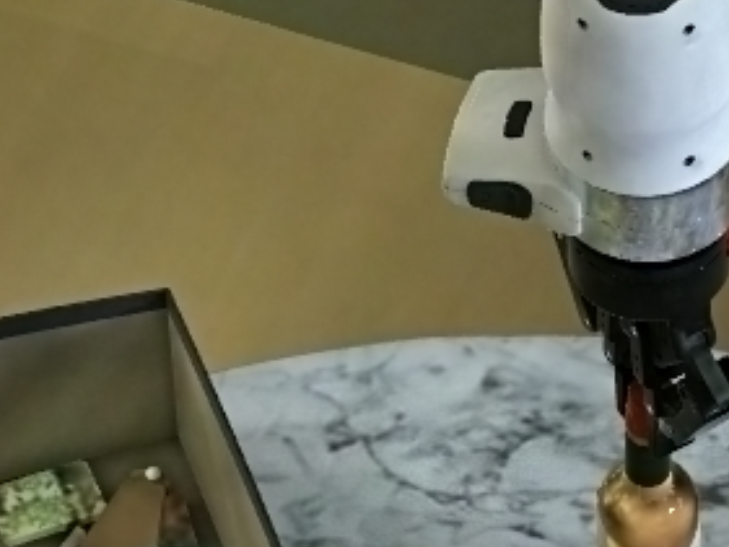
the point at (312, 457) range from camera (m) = 3.1
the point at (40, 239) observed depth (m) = 4.2
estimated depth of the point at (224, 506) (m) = 3.1
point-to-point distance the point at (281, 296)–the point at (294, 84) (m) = 0.2
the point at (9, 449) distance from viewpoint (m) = 3.1
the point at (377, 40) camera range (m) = 4.3
